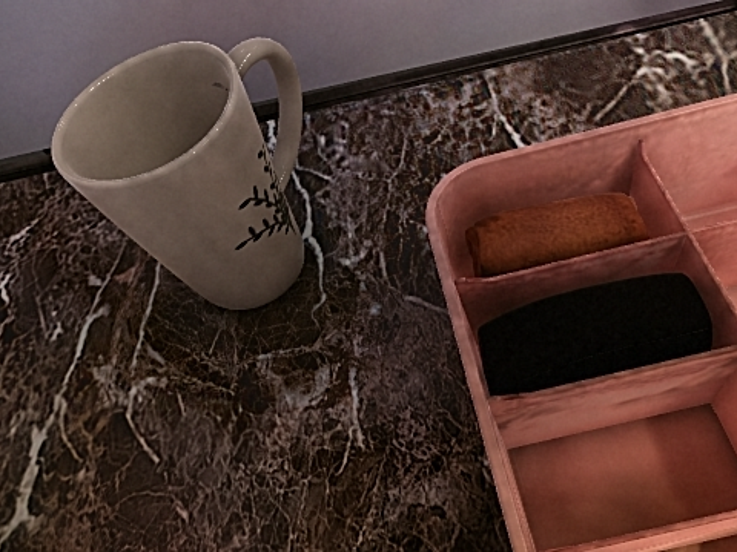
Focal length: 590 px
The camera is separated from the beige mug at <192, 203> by 0.284 m.
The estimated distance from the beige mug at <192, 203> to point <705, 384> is 0.253 m.
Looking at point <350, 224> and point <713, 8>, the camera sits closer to point <350, 224>.
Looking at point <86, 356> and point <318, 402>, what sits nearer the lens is point <318, 402>.
